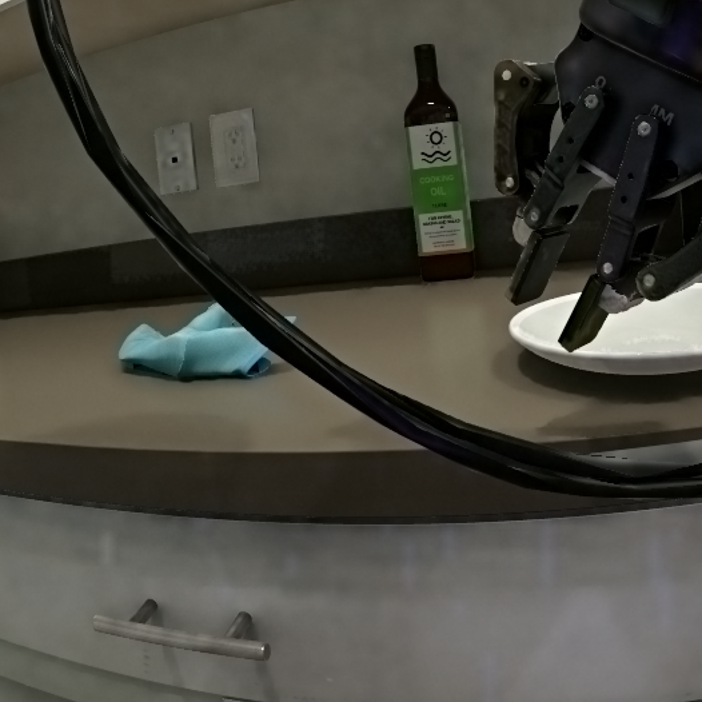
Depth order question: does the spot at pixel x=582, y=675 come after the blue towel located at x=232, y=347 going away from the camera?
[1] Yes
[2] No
[2] No
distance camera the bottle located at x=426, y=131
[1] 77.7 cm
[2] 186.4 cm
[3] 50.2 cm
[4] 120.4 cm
[1] 77.7 cm
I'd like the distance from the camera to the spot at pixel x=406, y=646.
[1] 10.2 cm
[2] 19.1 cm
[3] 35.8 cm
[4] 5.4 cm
[3] 35.8 cm
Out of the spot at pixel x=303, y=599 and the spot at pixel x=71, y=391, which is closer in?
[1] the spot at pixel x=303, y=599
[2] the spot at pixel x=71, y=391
[1] the spot at pixel x=303, y=599
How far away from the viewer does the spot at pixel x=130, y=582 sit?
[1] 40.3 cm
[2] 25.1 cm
[1] 40.3 cm
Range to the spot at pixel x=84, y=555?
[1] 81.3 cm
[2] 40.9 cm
[2] 40.9 cm
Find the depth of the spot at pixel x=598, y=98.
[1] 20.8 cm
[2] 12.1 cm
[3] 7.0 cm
[1] 20.8 cm
